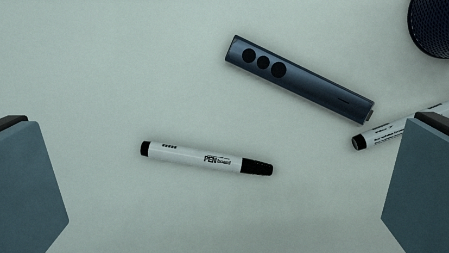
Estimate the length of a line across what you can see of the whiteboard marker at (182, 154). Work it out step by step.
Real size ≈ 10.1 cm
Opposite edges: (140, 147), (241, 165)
Apparent size = √((241 − 140)² + (165 − 147)²) = 103 px
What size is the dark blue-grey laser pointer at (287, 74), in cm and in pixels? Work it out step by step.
Real size ≈ 15.1 cm
Opposite edges: (229, 47), (371, 114)
Apparent size = √((371 − 229)² + (114 − 47)²) = 157 px
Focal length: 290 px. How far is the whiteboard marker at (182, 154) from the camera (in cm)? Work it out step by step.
Distance from the camera = focal length × real size / apparent size = 290 × 10.1 / 103 = 28.4 cm
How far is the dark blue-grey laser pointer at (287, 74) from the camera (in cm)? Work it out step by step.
Distance from the camera = focal length × real size / apparent size = 290 × 15.1 / 157 = 27.9 cm
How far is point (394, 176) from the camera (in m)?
0.070
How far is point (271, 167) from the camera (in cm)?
29.1
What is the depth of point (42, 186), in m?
0.066
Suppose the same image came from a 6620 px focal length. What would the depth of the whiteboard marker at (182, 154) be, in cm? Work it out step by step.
Distance from the camera = focal length × real size / apparent size = 6620 × 10.1 / 103 = 649.1 cm
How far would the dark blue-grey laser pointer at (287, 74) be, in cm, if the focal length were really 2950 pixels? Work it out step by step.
Distance from the camera = focal length × real size / apparent size = 2950 × 15.1 / 157 = 283.7 cm
